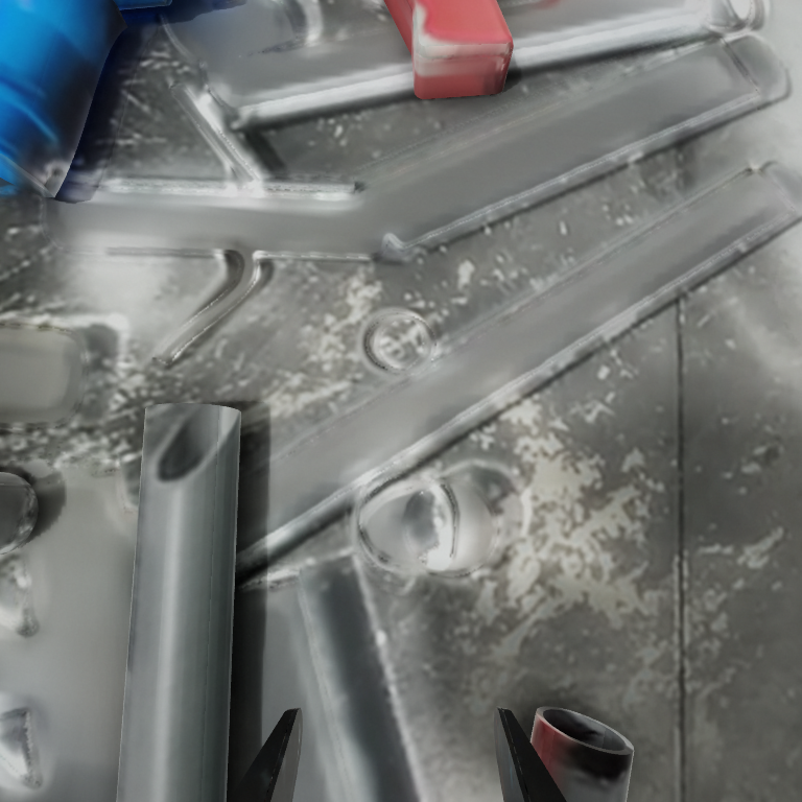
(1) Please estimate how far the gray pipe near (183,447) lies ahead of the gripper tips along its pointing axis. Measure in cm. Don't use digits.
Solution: five centimetres
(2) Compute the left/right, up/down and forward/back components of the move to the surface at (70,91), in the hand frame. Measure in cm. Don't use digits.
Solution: left: nine centimetres, up: twelve centimetres and forward: ten centimetres
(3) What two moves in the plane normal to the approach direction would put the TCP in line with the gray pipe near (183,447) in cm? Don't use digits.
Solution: left: five centimetres and up: three centimetres
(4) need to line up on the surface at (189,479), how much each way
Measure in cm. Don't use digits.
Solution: left: five centimetres and up: two centimetres
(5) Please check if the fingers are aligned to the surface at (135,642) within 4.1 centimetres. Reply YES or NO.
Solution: NO
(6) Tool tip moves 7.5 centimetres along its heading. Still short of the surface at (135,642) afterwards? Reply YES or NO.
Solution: NO
